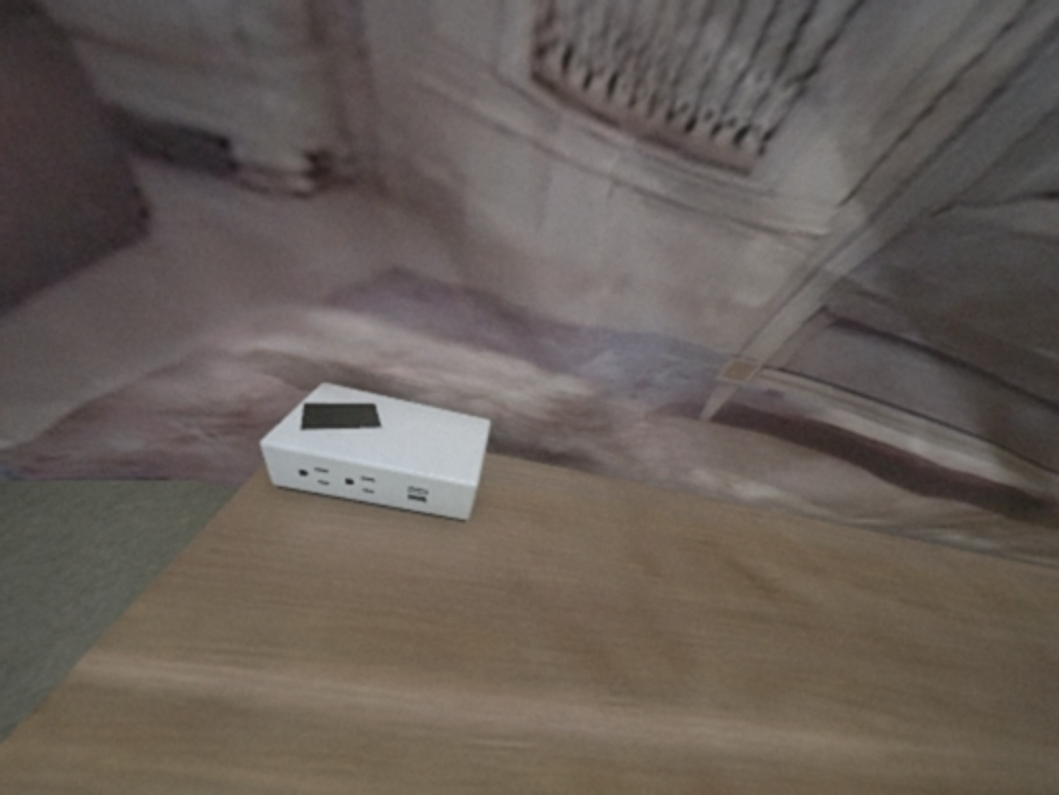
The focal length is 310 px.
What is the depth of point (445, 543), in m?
0.22
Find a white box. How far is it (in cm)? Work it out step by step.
Pixel: (325, 437)
Edges: (273, 429), (481, 471)
Size in the image = √((481 − 273)² + (471 − 429)²) = 212 px
Physical size ≈ 13.8 cm
Depth = focal length × physical size ÷ size in the image = 310 × 13.8 ÷ 212 = 20.2 cm
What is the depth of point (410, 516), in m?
0.23
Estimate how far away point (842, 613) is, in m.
0.27
